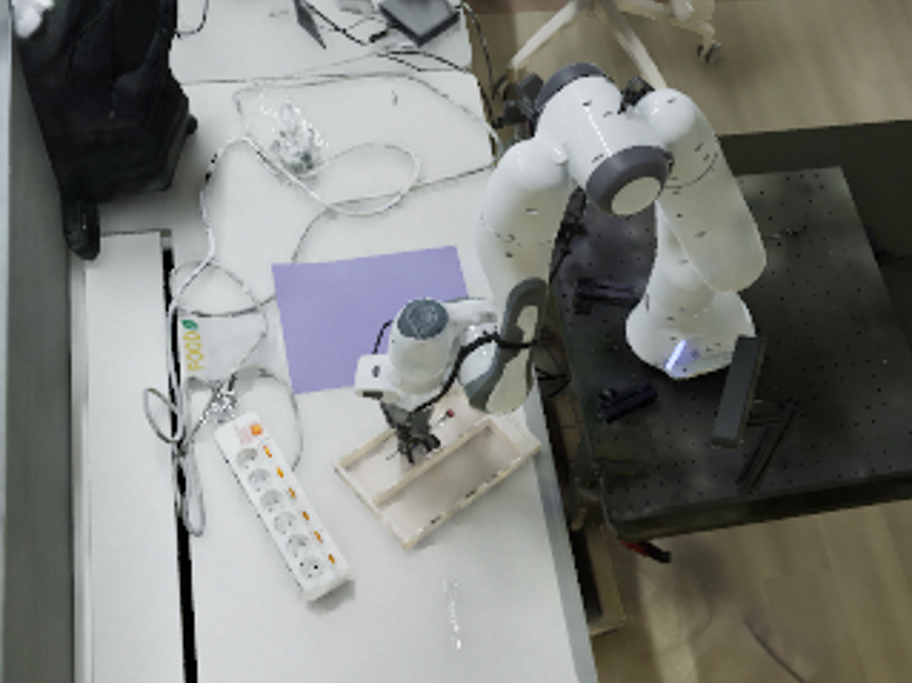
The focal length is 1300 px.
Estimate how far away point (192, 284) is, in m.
2.253
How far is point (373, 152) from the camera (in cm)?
244.0
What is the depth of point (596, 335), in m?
2.256
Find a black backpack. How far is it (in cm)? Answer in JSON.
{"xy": [121, 104], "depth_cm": 203.7}
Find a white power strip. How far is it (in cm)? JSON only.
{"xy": [293, 544], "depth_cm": 201.4}
